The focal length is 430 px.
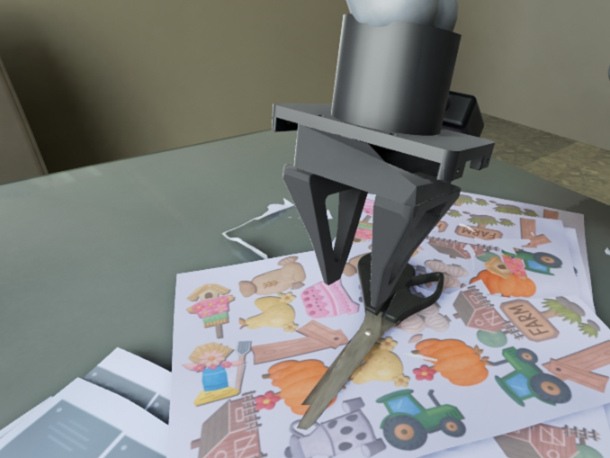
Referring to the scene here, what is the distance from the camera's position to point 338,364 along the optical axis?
26.6 cm

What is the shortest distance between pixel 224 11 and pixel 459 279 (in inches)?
41.79

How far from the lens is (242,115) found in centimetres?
130.7

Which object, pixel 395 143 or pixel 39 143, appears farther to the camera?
pixel 39 143

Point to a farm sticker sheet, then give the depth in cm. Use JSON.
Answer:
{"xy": [395, 401], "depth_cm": 24.2}

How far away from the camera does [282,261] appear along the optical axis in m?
0.374

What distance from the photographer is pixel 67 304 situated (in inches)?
14.08

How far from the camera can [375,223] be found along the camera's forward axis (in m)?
0.207

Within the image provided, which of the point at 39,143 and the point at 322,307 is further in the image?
the point at 39,143

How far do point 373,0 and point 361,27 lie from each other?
0.013 m

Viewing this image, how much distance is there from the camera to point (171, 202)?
0.495 m

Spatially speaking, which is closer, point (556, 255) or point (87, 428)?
point (87, 428)

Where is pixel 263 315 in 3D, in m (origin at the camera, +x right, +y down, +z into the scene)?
(-0.029, 0.063, 0.319)

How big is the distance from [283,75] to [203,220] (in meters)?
0.976

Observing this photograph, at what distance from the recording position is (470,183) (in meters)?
0.506

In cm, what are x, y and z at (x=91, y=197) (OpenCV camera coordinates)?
(-22.9, -3.3, 51.5)

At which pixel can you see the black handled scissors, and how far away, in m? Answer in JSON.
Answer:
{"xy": [347, 362], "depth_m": 0.267}

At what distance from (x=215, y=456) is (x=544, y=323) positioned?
9.09 inches

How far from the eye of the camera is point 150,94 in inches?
45.31
